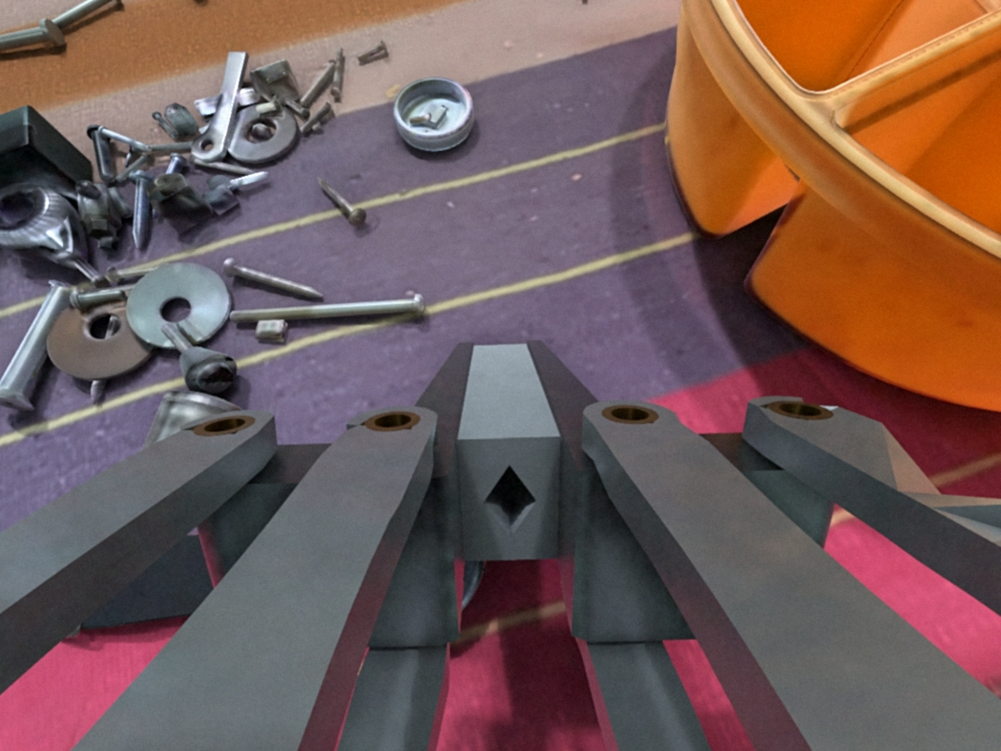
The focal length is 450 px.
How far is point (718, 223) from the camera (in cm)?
12.9
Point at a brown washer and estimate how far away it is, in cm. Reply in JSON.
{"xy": [72, 360], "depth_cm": 12.8}
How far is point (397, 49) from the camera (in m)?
0.17
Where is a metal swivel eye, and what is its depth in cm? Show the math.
Pixel: (33, 226)
Opposite edges: (40, 261), (64, 198)
Size in pixels = √((64 − 40)² + (261 − 198)²) = 67 px
Physical size ≈ 2.1 cm
Distance from the camera = focal length × physical size ÷ size in pixels = 450 × 2.1 ÷ 67 = 14.1 cm
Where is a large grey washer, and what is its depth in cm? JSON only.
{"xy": [161, 282], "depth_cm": 13.6}
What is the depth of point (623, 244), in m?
0.14
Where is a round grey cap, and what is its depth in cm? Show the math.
Pixel: (449, 121)
Opposite edges: (393, 113), (473, 113)
Size in pixels = 473 − 393 = 80 px
Physical size ≈ 2.7 cm
Distance from the camera = focal length × physical size ÷ size in pixels = 450 × 2.7 ÷ 80 = 15.2 cm
